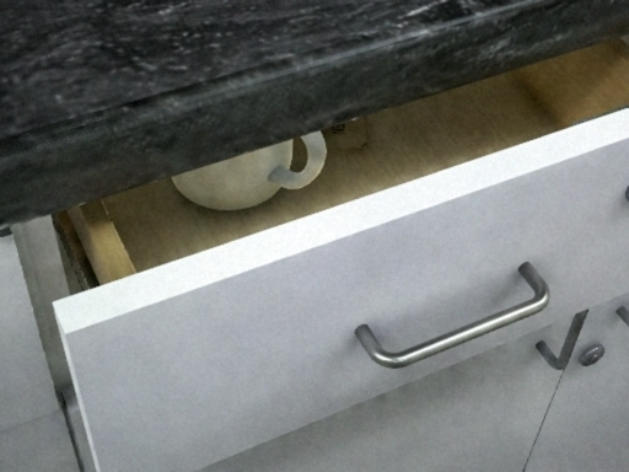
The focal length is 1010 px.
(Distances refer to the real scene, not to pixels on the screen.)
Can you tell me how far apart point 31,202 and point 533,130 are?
14.00 inches

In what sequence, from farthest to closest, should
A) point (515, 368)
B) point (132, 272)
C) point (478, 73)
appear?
point (515, 368) → point (478, 73) → point (132, 272)

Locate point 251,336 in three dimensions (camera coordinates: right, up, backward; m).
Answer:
(-0.030, -0.048, -0.486)

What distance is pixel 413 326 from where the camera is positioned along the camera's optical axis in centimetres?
55.0

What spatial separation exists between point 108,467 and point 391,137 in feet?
0.916

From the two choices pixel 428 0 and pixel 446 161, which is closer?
pixel 428 0

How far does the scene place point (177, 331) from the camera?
0.456 metres

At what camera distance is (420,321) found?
1.806ft

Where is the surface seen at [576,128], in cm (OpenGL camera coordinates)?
(13.4, 5.5, -51.7)

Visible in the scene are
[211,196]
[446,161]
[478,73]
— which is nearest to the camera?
[478,73]

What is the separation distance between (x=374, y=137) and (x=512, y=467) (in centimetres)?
45.3

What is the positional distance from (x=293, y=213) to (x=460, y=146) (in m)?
0.124

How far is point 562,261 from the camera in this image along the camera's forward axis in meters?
0.576

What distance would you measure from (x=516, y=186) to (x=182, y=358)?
0.600ft

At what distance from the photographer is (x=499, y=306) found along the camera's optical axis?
580 mm

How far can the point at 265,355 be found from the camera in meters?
0.504

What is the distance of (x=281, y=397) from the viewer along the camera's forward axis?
1.772 ft

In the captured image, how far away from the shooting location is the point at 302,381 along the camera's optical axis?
21.19 inches

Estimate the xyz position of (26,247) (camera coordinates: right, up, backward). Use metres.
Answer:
(-0.142, -0.006, -0.499)

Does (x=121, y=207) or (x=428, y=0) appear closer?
(x=428, y=0)

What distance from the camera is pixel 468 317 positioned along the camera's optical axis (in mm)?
573

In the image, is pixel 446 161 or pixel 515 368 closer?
pixel 446 161

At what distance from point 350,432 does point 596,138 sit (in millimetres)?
335
